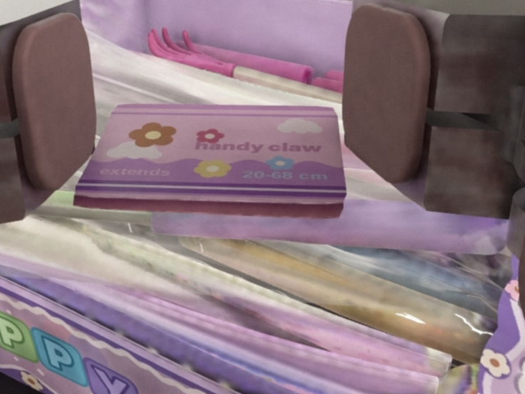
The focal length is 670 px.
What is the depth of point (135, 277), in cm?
17.5
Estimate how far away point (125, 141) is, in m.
0.15
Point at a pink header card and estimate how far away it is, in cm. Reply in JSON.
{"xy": [231, 162], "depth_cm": 14.2}
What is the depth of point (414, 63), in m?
0.11
